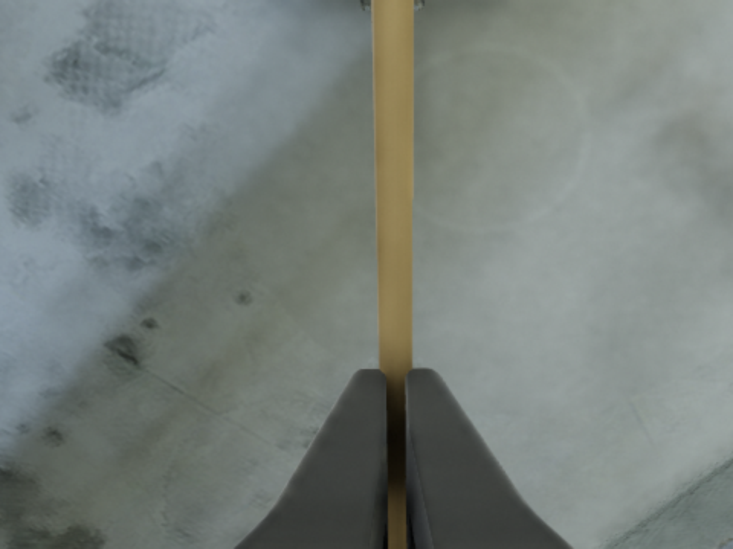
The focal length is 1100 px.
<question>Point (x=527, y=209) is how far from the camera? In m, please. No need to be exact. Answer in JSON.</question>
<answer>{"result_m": 0.19}</answer>
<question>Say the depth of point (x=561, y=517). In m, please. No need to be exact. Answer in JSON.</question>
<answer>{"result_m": 0.23}</answer>
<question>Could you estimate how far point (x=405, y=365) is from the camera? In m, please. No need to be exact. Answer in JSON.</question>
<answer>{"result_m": 0.11}</answer>
